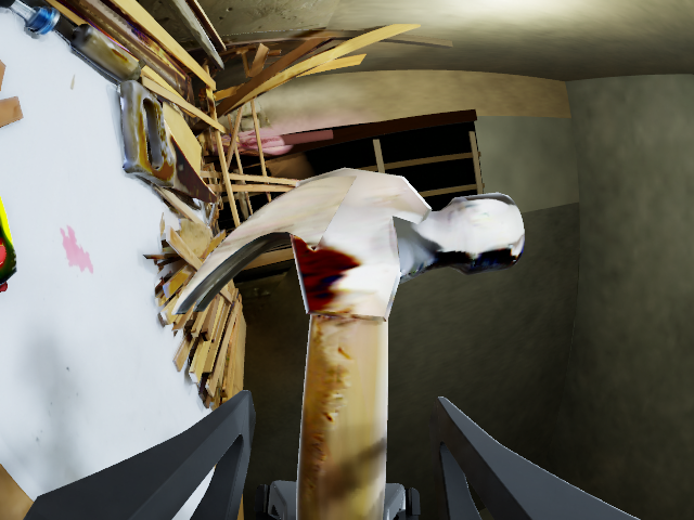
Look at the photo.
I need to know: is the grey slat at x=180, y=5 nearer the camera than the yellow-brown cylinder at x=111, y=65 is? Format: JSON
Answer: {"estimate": false}
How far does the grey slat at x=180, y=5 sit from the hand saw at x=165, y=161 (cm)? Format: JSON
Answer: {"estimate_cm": 23.8}
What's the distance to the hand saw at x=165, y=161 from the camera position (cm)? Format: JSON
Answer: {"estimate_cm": 43.4}
